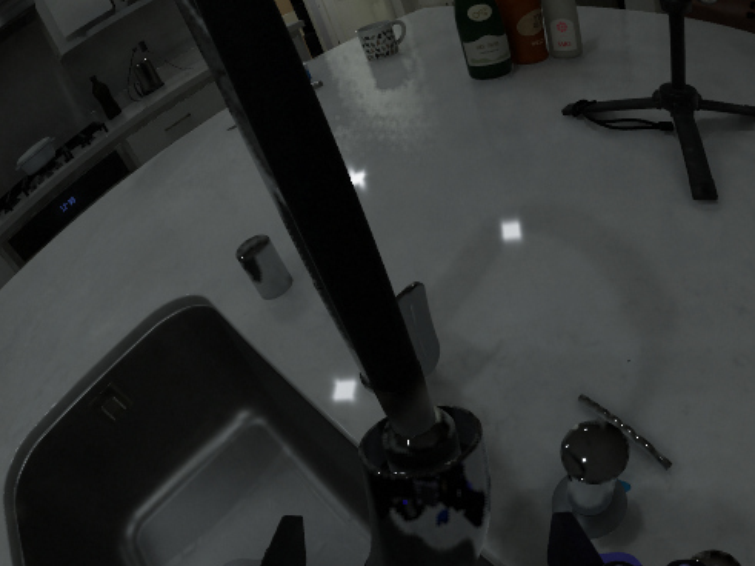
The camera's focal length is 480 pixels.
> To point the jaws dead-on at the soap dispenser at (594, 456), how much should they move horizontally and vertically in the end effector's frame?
Jog 8.9 cm right and 0.2 cm up.
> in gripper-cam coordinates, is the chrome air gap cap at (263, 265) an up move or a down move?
Direction: up.
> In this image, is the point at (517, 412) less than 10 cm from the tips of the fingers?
nope
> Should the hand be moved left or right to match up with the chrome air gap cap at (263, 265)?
Hmm, left.
